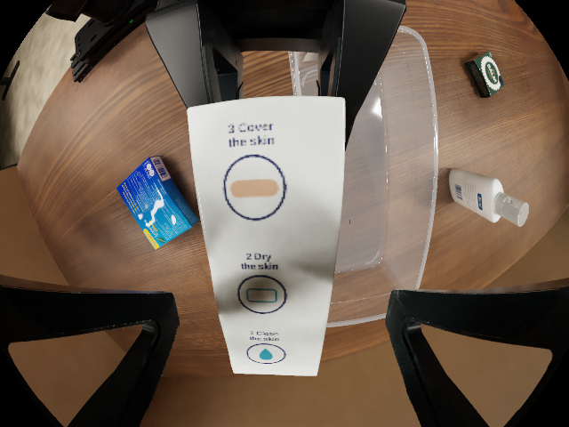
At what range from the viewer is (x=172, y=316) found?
62 millimetres

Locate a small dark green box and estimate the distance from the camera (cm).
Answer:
(488, 81), 18.3 cm

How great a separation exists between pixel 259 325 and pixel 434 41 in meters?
0.398

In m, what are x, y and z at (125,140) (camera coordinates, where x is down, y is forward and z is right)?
(-0.111, 0.253, -0.241)

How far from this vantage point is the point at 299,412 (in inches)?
12.09

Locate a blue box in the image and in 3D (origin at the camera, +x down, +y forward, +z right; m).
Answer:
[163, 221], at (0.010, 0.262, -0.165)

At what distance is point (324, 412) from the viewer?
28.9 cm

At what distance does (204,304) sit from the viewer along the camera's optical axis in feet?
1.152

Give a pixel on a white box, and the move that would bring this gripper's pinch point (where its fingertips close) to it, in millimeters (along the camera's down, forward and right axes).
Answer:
(277, 287), offset (-12, -8, -1)

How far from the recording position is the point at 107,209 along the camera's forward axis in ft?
0.956

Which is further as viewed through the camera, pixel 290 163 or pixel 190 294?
pixel 190 294

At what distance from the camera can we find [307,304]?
6.3 cm

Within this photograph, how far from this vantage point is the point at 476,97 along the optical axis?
0.713 feet

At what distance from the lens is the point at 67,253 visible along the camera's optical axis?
0.333 meters

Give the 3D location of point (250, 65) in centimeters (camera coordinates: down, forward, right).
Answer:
(-18.5, 22.4, -4.3)

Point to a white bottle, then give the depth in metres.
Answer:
(476, 184), 0.204 metres

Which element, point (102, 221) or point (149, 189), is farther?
point (102, 221)

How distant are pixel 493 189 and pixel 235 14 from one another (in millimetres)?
302

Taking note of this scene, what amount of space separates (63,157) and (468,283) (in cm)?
89.3

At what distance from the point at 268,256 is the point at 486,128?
422mm

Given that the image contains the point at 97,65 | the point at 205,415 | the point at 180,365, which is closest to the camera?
the point at 97,65
